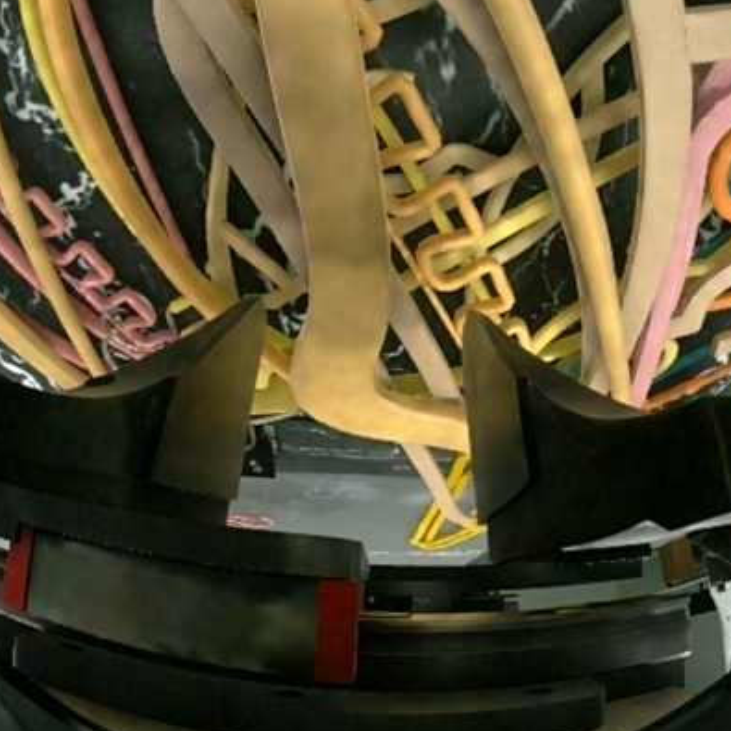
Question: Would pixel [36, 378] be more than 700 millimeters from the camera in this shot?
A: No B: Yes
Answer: A: No

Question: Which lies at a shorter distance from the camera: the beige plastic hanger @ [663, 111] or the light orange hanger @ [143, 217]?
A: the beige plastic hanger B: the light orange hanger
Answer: A: the beige plastic hanger

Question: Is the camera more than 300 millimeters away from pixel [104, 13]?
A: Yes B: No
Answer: B: No

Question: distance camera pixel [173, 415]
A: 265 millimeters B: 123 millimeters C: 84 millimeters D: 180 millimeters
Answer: C: 84 millimeters

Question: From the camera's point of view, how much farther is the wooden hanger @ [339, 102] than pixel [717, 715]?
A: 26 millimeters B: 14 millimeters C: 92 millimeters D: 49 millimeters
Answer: C: 92 millimeters

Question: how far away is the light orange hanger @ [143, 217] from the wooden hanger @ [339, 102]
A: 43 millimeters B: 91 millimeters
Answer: B: 91 millimeters

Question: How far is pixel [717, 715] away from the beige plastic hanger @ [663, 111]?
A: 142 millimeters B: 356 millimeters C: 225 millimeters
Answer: A: 142 millimeters

